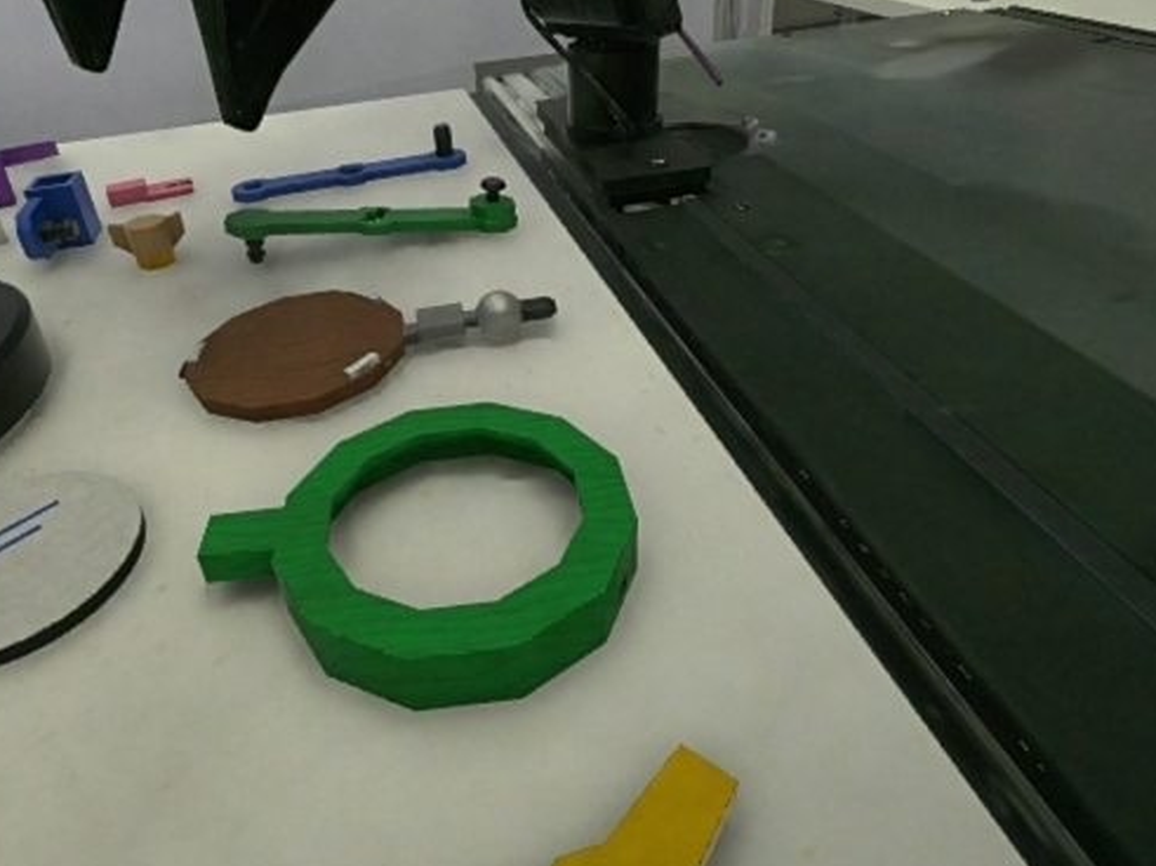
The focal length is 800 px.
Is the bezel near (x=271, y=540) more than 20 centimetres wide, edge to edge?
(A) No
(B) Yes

A

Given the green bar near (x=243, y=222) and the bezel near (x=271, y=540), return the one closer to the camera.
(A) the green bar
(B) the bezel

B

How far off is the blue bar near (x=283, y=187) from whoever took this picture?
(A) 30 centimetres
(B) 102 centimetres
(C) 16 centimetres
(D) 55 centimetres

D

